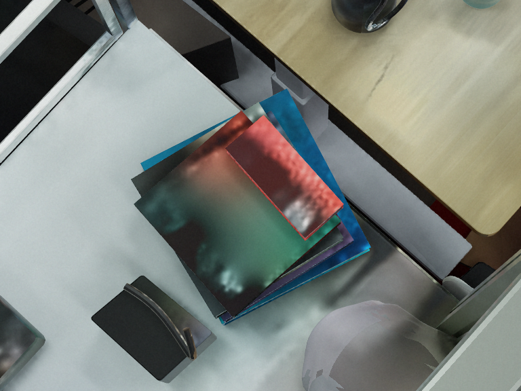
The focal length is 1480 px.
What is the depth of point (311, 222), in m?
1.719
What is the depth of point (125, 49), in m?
1.903
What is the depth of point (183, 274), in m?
1.855
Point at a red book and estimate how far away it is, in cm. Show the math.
Position in the image: (302, 204)
Edges: (243, 131), (325, 223)
Size in the image = sqrt((325 - 243)^2 + (223 - 131)^2) = 123 px
Physical size ≈ 14.4 cm
Depth = focal length * physical size / size in the image = 1480 * 14.4 / 123 = 173.3 cm
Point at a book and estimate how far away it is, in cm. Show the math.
Position in the image: (246, 235)
Edges: (188, 156), (287, 270)
Size in the image = sqrt((287 - 188)^2 + (270 - 156)^2) = 151 px
Physical size ≈ 18.0 cm
Depth = focal length * physical size / size in the image = 1480 * 18.0 / 151 = 176.4 cm
